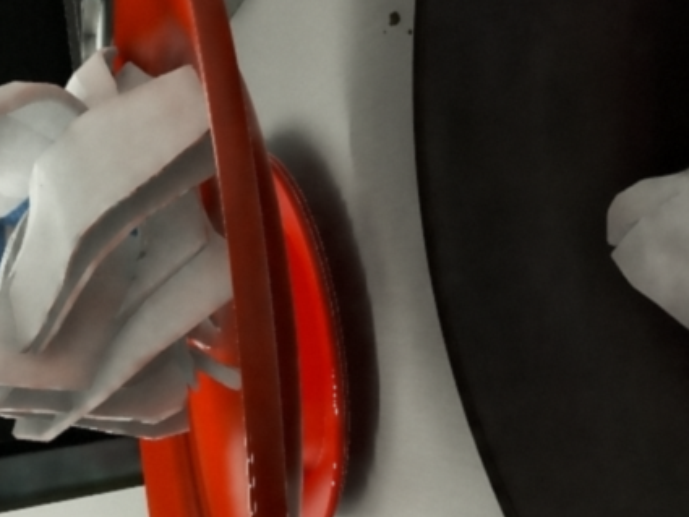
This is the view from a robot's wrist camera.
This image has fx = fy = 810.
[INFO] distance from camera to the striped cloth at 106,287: 203 mm.
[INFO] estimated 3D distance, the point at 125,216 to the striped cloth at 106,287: 30 mm.
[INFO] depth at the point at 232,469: 236 mm.
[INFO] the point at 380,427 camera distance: 446 mm.
